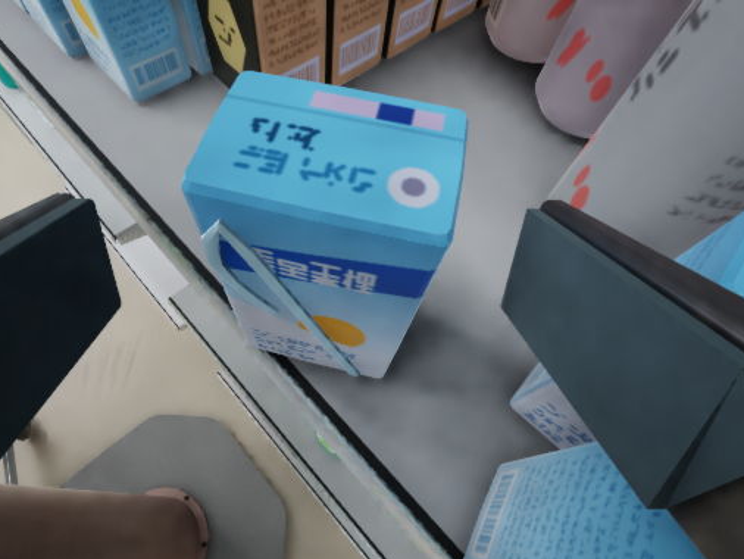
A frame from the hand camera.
1. In the wrist-mounted camera's picture, how far above or below the tool's aim does the small blue drink carton located at 343,186 appear? Use a full sentence.
In the wrist view, the vertical jog that puts the tool tip in line with the small blue drink carton located at 343,186 is 12 millimeters up.
2. fingertips to point 122,74 under 100 millimeters?
no
3. sideways + vertical offset from gripper axis to point 677,112
Use a full sentence.
Aligning the claw with point 677,112 in the tool frame takes 97 millimeters to the right and 19 millimeters up.
4. Point 524,61, relative to the gripper: left side or right side? Use a full sentence.
The side of the gripper that point 524,61 is on is the right.
5. vertical offset of point 524,61 from the tool axis in the tool frame? Use a full sentence.
In the gripper frame, point 524,61's up/down displacement from the approach line is 30 millimeters up.
6. find the forward offset of the small blue drink carton located at 343,186 from the fingertips along the tool axis
Use a full sentence.
The fingertips would draw level with the small blue drink carton located at 343,186 after a forward move of 5 millimeters.
